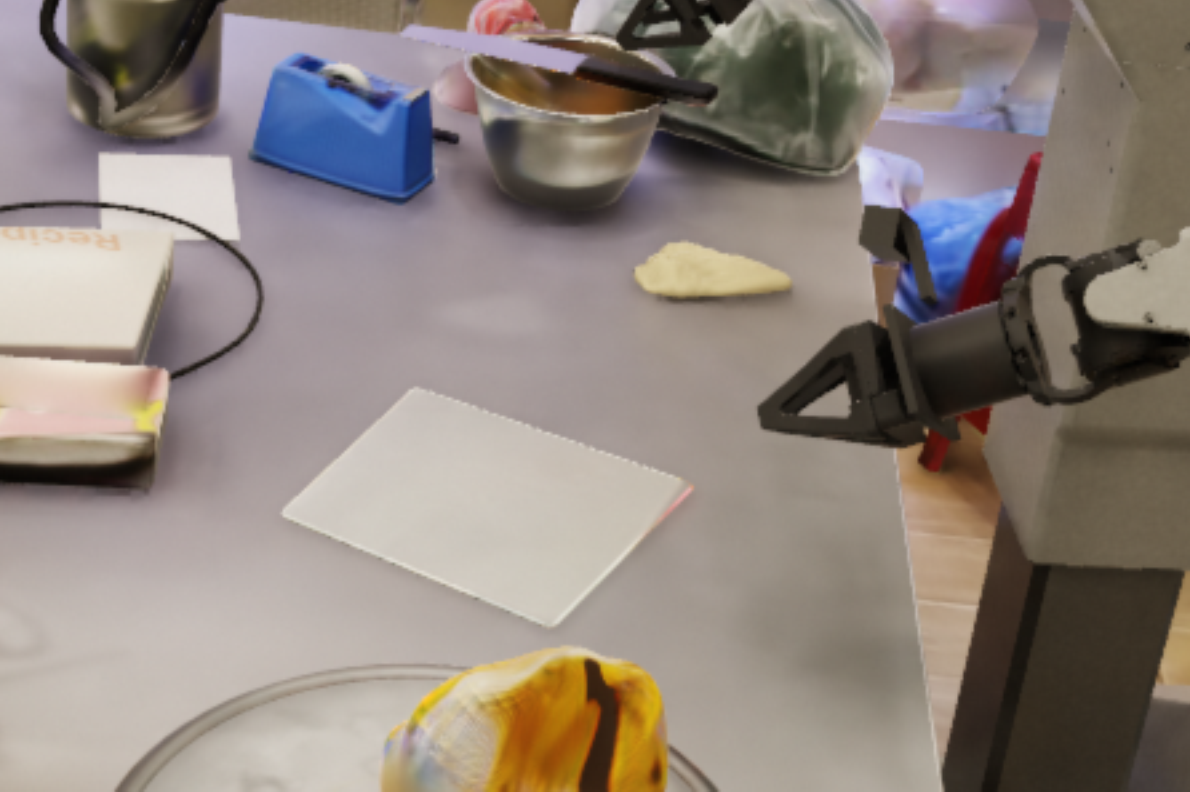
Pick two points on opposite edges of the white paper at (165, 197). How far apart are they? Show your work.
True size ≈ 10.6 cm
Endpoints: (99, 197), (234, 197)
Size in pixels = 234 - 99 = 135 px
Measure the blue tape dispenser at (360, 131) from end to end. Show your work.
True size ≈ 14.6 cm
Endpoints: (264, 103), (434, 153)
Size in pixels = √((434 - 264)² + (153 - 103)²) = 177 px
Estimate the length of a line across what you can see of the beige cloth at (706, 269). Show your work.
True size ≈ 11.7 cm
Endpoints: (633, 269), (778, 269)
Size in pixels = 778 - 633 = 145 px
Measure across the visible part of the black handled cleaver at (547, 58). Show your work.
True size ≈ 27.5 cm
Endpoints: (411, 26), (716, 98)
Size in pixels = √((716 - 411)² + (98 - 26)²) = 313 px
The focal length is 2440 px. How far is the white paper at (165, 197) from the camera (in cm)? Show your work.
Distance = focal length · true size / size in pixels = 2440 · 10.6 / 135 = 191.6 cm
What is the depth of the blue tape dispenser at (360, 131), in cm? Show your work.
Distance = focal length · true size / size in pixels = 2440 · 14.6 / 177 = 201.3 cm
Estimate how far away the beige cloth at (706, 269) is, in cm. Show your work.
Distance = focal length · true size / size in pixels = 2440 · 11.7 / 145 = 196.9 cm
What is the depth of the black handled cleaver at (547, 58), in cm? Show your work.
Distance = focal length · true size / size in pixels = 2440 · 27.5 / 313 = 214.4 cm
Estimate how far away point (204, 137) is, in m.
2.07
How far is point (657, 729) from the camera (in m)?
1.14
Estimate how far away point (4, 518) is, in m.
1.54
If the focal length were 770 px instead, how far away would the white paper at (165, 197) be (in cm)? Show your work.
Distance = focal length · true size / size in pixels = 770 · 10.6 / 135 = 60.5 cm
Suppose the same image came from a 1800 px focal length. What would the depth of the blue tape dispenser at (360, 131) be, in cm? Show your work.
Distance = focal length · true size / size in pixels = 1800 · 14.6 / 177 = 148.5 cm
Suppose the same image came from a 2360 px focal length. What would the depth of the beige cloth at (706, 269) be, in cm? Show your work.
Distance = focal length · true size / size in pixels = 2360 · 11.7 / 145 = 190.4 cm
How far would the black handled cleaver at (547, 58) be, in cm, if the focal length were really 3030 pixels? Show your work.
Distance = focal length · true size / size in pixels = 3030 · 27.5 / 313 = 266.2 cm
